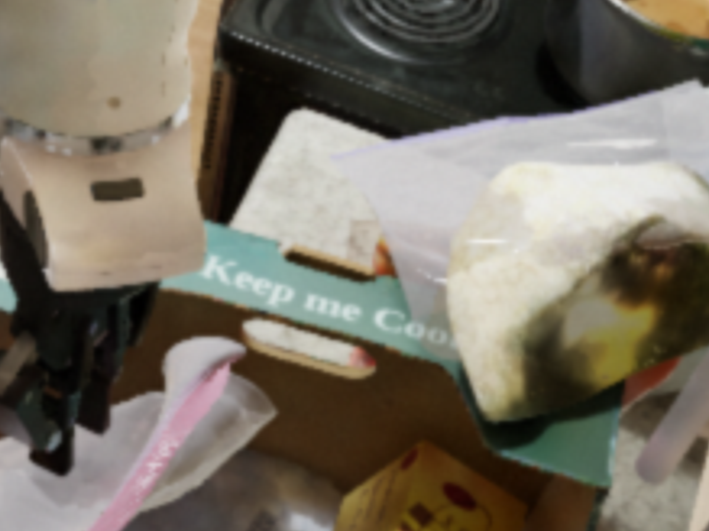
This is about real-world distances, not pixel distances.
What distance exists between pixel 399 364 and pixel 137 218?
45.6cm

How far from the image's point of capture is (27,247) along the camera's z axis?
669 millimetres

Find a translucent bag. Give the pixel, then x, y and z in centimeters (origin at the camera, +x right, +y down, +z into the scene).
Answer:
[545, 309], at (11.0, 2.5, 90.3)

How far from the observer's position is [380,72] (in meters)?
1.408

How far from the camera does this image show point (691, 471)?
4.187 feet

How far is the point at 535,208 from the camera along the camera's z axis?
92.9cm

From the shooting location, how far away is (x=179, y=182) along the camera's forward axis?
2.063ft

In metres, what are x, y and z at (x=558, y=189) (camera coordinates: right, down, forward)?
(0.122, -0.046, 0.932)

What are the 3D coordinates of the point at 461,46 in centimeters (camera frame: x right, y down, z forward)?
(10.2, -20.8, 147.4)

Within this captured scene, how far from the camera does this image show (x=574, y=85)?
140.4cm

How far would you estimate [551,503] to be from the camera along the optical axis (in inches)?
42.46

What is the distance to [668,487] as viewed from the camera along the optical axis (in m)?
1.264
